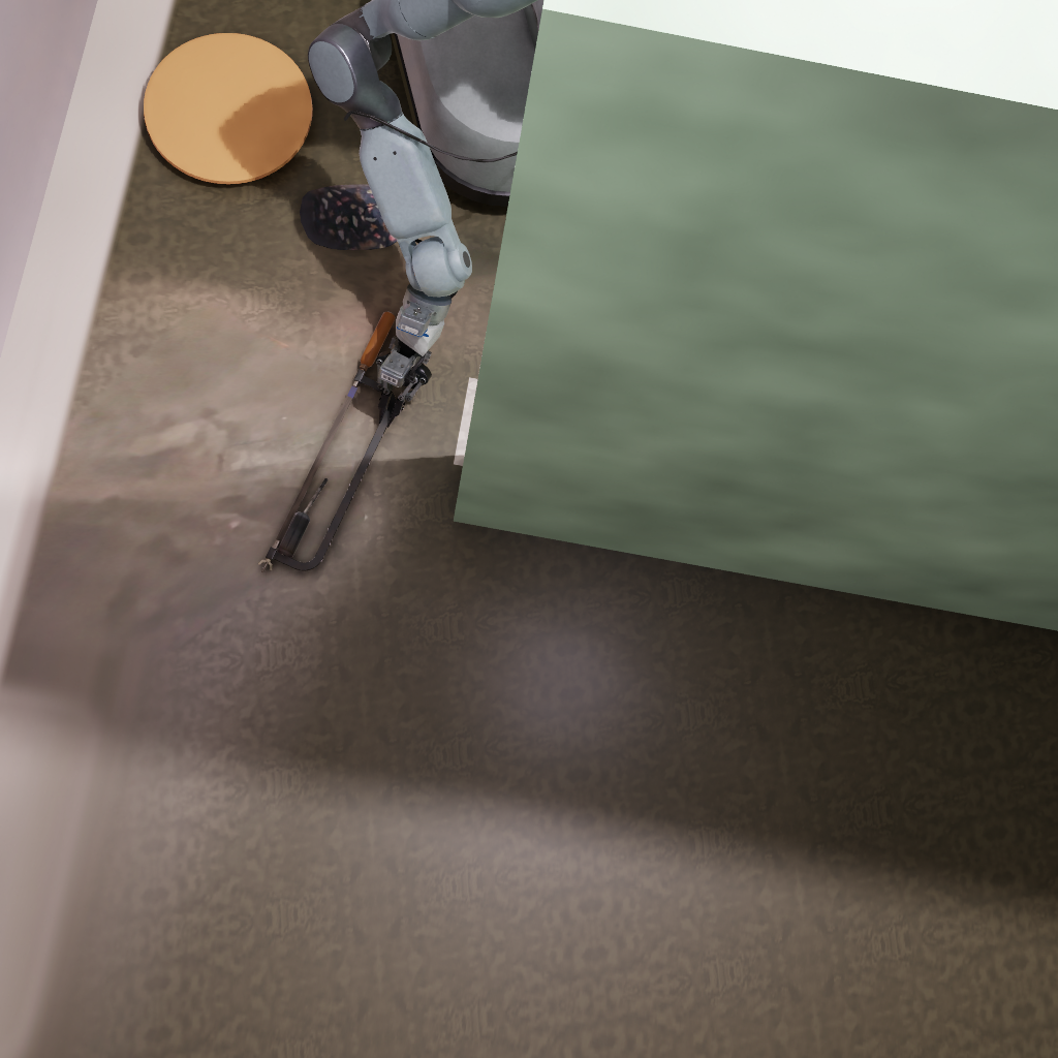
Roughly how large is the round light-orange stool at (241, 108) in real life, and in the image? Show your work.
Real size ~ 29.1 cm
Opposite edges: (143, 108), (311, 108)
Size in pixels = 311 - 143 = 168 px
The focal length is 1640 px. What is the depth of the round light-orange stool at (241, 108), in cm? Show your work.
Distance = focal length * real size / size in pixels = 1640 * 29.1 / 168 = 284.1 cm
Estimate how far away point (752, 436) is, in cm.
215.1
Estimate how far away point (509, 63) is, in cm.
269.0
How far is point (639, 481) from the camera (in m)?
2.402
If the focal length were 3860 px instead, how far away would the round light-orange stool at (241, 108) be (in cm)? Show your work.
Distance = focal length * real size / size in pixels = 3860 * 29.1 / 168 = 668.6 cm
